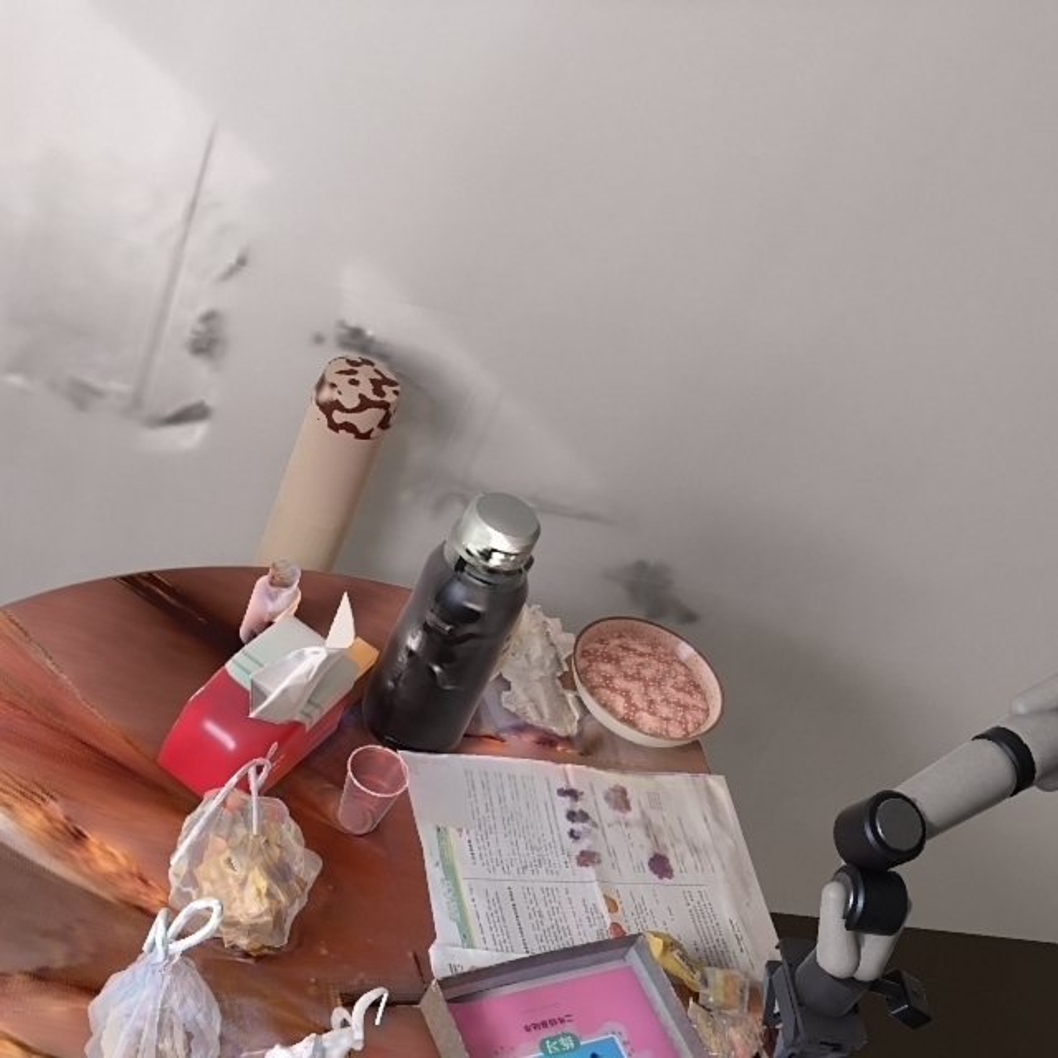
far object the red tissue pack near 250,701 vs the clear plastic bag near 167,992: the red tissue pack
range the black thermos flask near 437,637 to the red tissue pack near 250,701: 0.6 ft
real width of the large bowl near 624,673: 0.6 ft
